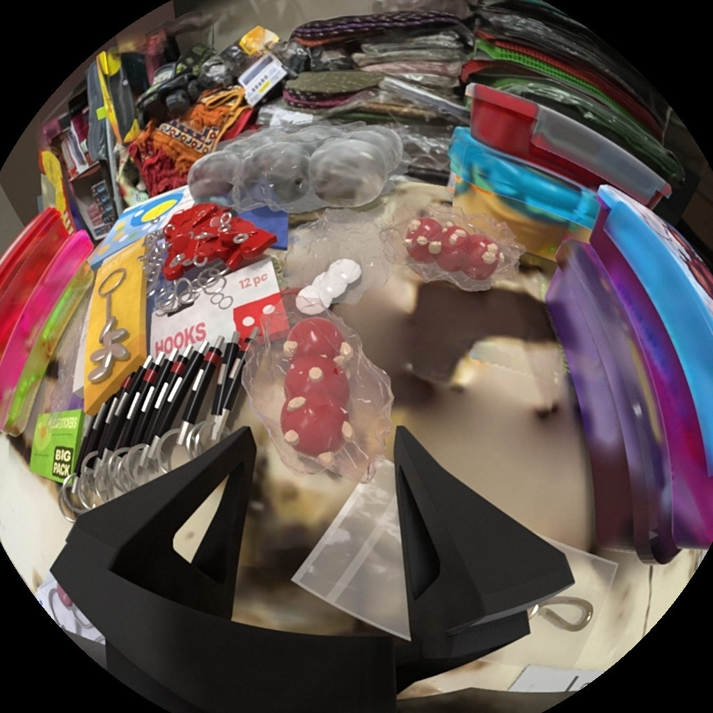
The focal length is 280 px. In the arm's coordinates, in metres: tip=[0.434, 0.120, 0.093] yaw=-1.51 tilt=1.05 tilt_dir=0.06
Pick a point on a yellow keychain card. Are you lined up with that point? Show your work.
Yellow keychain card: pixel (124, 333)
Spot straight below the gripper: (324, 446)
Offset right in the picture ≈ -0.126 m
Offset up in the picture ≈ 0.051 m
Picture right, in the arm's axes = (cos(yaw), sin(yaw)) = (cos(-1.51), sin(-1.51)) = (0.061, -0.998)
Picture up, in the arm's axes = (-sin(yaw), cos(yaw)) = (0.998, 0.061)
Move = offset right × picture right + offset up × picture up = -0.126 × (0.061, -0.998) + 0.051 × (0.998, 0.061) = (0.043, 0.129) m
Target = tip + move = (0.434, 0.120) + (0.043, 0.129) = (0.477, 0.249) m
Distance to move = √(0.043² + 0.129²) = 0.136 m
Lined up (within 0.02 m)? 0.136 ≥ 0.02, so no
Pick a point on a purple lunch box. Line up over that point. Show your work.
Purple lunch box: pixel (574, 286)
Spot straight below the gripper: (324, 446)
Offset right in the picture ≈ 0.139 m
Offset up in the picture ≈ 0.070 m
Picture right, in the arm's axes = (cos(yaw), sin(yaw)) = (cos(-1.51), sin(-1.51)) = (0.061, -0.998)
Picture up, in the arm's axes = (-sin(yaw), cos(yaw)) = (0.998, 0.061)
Move = offset right × picture right + offset up × picture up = 0.139 × (0.061, -0.998) + 0.070 × (0.998, 0.061) = (0.078, -0.134) m
Target = tip + move = (0.434, 0.120) + (0.078, -0.134) = (0.512, -0.014) m
Distance to move = √(0.078² + (-0.134)²) = 0.155 m
Lined up to begin with (within 0.02 m)? 0.155 ≥ 0.02, so no
